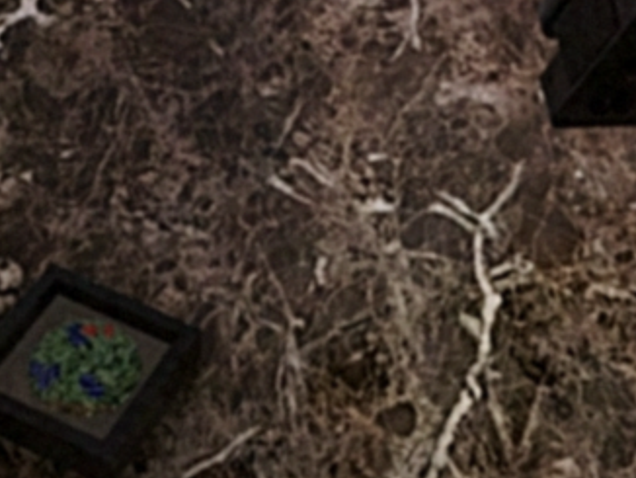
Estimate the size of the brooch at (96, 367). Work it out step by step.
Actual size ≈ 4.4 cm
Edge pixels: (27, 367), (142, 367)
Size in pixels = 142 - 27 = 115 px
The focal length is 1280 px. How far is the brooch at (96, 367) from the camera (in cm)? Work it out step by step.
Depth = focal length · actual size / size in pixels = 1280 · 4.4 / 115 = 49.0 cm
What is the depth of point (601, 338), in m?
0.544
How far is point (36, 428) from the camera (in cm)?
46.7
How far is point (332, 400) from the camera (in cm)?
51.1
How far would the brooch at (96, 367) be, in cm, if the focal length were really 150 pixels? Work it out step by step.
Depth = focal length · actual size / size in pixels = 150 · 4.4 / 115 = 5.7 cm
